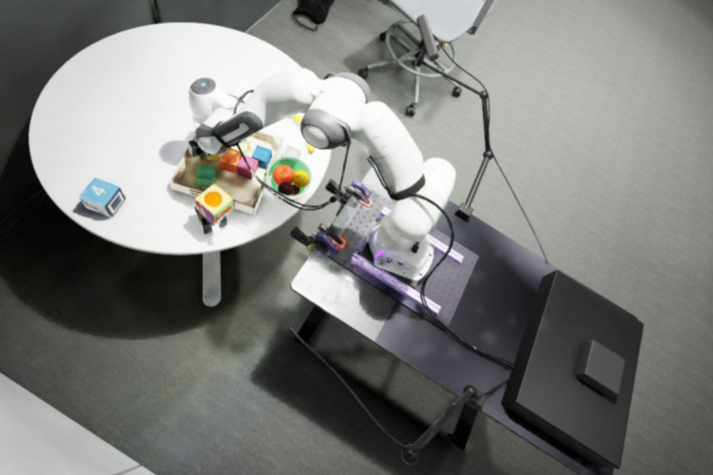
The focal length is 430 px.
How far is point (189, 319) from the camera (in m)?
1.920
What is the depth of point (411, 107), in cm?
276.8
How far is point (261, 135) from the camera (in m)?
1.560
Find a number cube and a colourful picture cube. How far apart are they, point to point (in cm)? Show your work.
Number cube: pixel (102, 193), depth ≈ 127.3 cm
Colourful picture cube: pixel (214, 212), depth ≈ 125.2 cm
Gap across the image ≈ 34.5 cm
Depth gap = 127.3 - 125.2 = 2.1 cm
Total distance = √(gap across the image² + depth gap²) = √(34.5² + 2.1²) = 34.6 cm
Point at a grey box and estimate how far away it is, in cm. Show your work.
Position in the image: (601, 360)
Edges: (590, 385), (611, 351)
Size in the image = √((611 - 590)² + (385 - 351)²) = 40 px
Real size ≈ 12.7 cm
Distance = focal length × real size / size in the image = 430 × 12.7 / 40 = 136.5 cm
